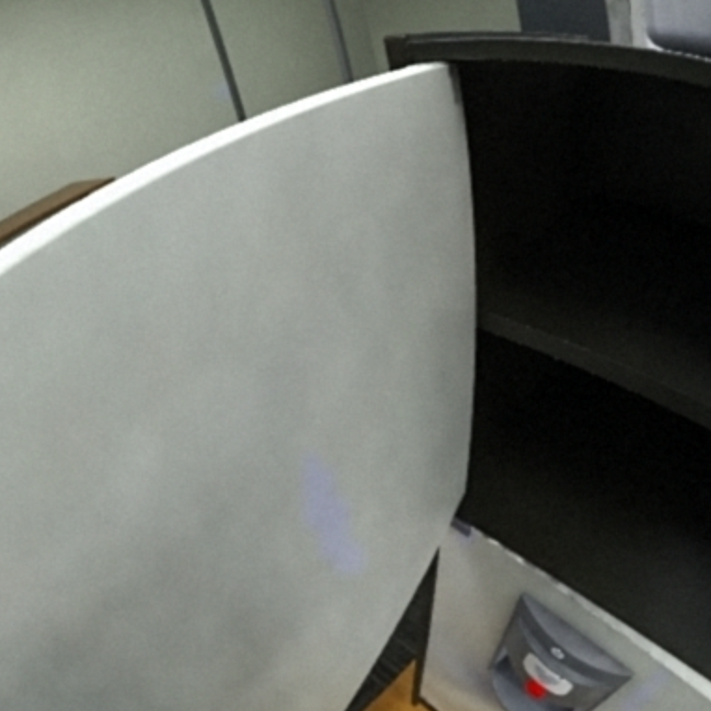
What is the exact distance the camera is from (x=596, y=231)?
1.136 feet

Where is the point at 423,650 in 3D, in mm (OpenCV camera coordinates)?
(101, 355, 534)

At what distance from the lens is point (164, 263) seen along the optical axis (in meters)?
0.074

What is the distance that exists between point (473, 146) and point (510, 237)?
0.080m

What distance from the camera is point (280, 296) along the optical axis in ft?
0.342

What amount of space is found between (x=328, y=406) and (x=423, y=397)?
0.275 feet

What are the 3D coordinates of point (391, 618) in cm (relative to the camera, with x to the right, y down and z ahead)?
(2.7, 14.8, 25.7)

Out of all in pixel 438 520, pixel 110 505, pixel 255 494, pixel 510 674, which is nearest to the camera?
pixel 110 505

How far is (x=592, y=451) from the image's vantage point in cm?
37.5

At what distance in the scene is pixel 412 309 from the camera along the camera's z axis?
177 mm

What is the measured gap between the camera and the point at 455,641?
1.503ft

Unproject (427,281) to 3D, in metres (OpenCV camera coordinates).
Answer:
(0.028, -0.028, 0.187)

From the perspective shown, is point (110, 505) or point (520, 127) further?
point (520, 127)

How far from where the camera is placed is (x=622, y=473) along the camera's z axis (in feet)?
1.158

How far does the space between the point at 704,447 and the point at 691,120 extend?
0.268 meters

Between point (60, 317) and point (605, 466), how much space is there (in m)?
0.399

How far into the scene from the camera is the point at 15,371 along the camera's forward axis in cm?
5.3

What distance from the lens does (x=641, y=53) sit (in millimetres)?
129

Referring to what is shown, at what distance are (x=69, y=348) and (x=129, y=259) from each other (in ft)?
0.054

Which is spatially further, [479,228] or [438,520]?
[438,520]

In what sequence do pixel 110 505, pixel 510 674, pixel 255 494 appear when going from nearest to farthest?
pixel 110 505
pixel 255 494
pixel 510 674

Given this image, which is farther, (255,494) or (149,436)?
(255,494)

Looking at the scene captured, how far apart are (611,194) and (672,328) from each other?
0.226 metres
